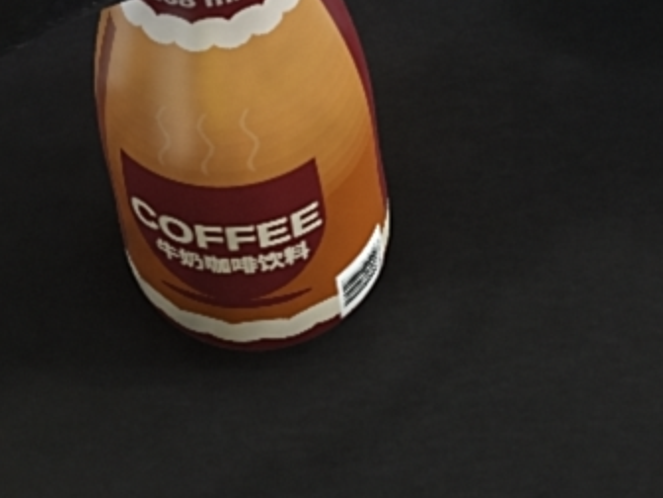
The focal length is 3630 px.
Straight-line distance, the brown coffee bottle at column 267, row 115 to the spot at column 119, row 251: 0.103 meters.
Seen from the camera, the brown coffee bottle at column 267, row 115 lies at a depth of 0.750 meters.
Relative to the camera, the spot at column 281, row 305 sits at a depth of 0.801 meters.
The distance from the camera to the spot at column 119, row 251 is 0.842 meters.
Straight-line distance, the spot at column 399, row 194 to the spot at column 145, row 265: 0.070 meters.
The depth at the spot at column 145, row 265 is 0.807 meters.
